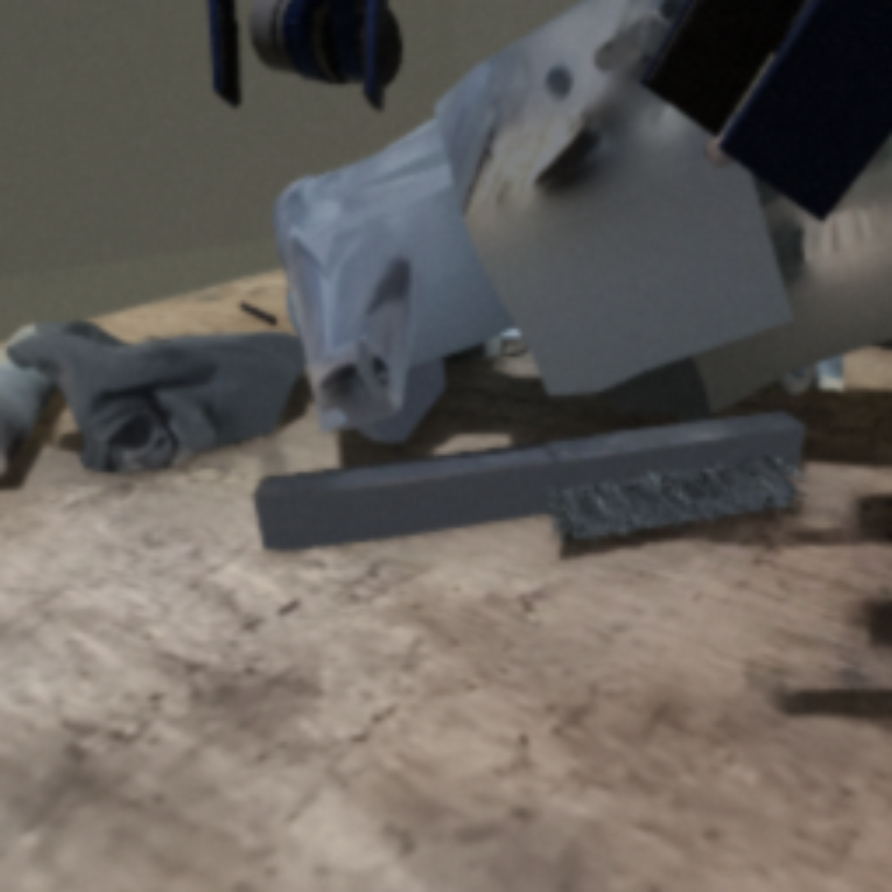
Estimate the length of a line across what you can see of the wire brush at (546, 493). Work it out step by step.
Actual size ≈ 21.9 cm
Edge pixels: (259, 530), (797, 462)
Size in pixels = √((797 − 259)² + (530 − 462)²) = 542 px
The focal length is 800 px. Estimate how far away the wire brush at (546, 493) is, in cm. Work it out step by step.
Distance from the camera = focal length × actual size ÷ size in pixels = 800 × 21.9 ÷ 542 = 32.3 cm
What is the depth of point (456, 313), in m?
0.350
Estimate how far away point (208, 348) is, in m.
0.383
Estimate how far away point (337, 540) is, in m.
0.292
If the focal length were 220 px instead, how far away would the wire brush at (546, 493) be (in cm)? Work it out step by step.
Distance from the camera = focal length × actual size ÷ size in pixels = 220 × 21.9 ÷ 542 = 8.9 cm
